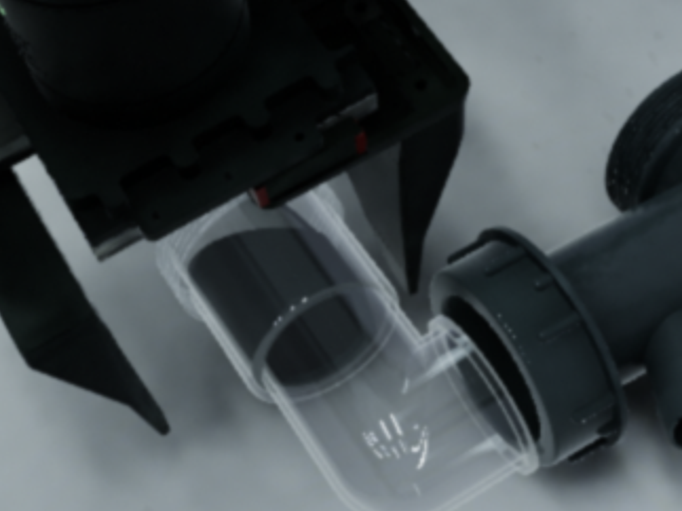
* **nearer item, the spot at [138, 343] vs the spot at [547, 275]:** spot at [547, 275]
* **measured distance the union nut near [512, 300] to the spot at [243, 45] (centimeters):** 9.5
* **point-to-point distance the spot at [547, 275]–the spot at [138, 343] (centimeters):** 14.7
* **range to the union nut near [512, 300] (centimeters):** 38.3
